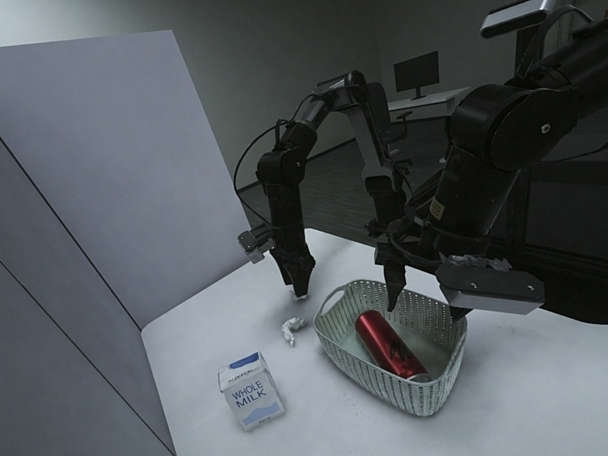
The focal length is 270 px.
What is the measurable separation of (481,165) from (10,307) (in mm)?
415

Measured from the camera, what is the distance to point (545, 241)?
61.8 cm

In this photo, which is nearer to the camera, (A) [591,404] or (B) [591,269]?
(A) [591,404]

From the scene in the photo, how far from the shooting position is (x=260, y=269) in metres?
0.836

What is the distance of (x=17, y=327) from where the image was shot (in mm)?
227

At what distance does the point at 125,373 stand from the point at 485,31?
78.1 centimetres

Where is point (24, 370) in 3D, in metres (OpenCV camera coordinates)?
(-0.210, 0.107, 0.204)

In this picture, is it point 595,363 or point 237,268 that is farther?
point 237,268

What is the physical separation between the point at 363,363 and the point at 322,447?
132 millimetres

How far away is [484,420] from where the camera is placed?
352mm

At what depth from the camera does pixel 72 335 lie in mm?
318

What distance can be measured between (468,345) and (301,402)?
0.288 meters

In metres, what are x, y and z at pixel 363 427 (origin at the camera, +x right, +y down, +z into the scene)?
(0.084, 0.281, 0.382)

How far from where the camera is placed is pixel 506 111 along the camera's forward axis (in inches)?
7.71

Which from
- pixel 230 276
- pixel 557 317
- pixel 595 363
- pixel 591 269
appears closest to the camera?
pixel 595 363

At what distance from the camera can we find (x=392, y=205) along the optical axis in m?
0.759

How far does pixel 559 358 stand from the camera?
15.48 inches

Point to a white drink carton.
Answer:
(245, 384)

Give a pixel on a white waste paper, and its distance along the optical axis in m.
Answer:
[295,323], 0.561 m
